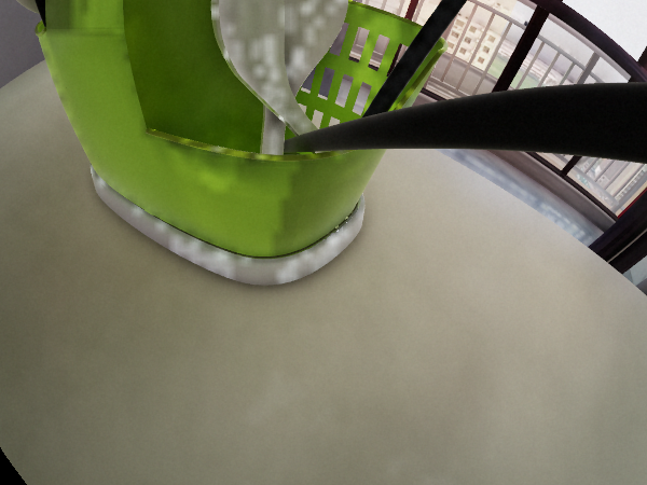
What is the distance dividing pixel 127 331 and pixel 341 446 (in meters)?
0.13

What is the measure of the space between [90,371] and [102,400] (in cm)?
1.8

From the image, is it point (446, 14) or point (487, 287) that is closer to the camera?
point (446, 14)

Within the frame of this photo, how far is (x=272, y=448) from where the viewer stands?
118mm

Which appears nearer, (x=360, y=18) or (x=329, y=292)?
(x=360, y=18)

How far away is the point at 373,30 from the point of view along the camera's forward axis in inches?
4.85

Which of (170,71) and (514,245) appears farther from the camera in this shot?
(514,245)

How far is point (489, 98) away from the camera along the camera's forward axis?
19mm

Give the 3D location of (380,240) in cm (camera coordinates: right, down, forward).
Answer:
(4.0, -0.1, 20.0)

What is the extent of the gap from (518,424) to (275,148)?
229mm

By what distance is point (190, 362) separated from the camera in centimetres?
13.4

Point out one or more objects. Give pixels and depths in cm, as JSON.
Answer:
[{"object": "white spoon", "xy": [250, 41], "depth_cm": 10.4}]

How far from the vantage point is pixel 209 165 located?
0.10 metres

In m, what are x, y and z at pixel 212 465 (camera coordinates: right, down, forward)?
(-0.057, 0.110, 0.107)

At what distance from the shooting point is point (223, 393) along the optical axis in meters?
0.13

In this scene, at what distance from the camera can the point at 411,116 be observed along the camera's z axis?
0.03m

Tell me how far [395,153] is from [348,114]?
0.362 feet

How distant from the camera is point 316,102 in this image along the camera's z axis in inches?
6.67
